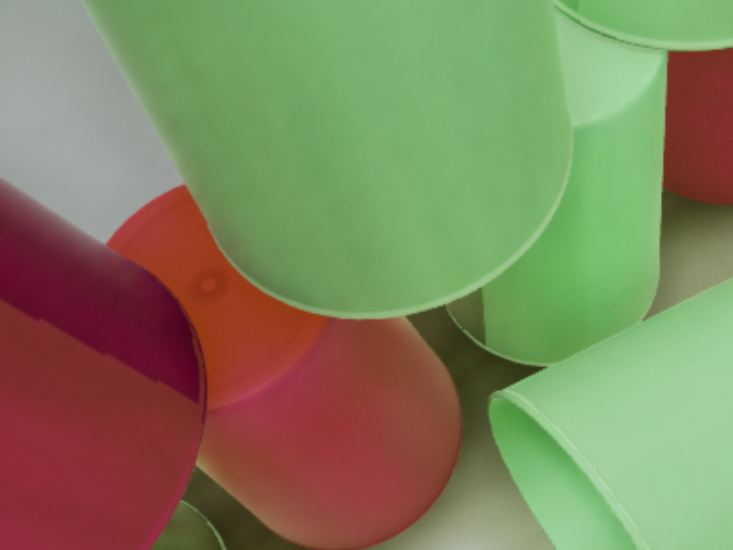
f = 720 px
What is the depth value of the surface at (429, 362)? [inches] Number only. 6.3
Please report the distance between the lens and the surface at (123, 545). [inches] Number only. 3.7
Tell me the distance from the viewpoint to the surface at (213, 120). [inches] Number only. 3.0
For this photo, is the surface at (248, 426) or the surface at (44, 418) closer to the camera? surface at (44, 418)
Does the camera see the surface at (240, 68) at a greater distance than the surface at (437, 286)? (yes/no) No
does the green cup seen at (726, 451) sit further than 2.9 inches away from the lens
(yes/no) Yes
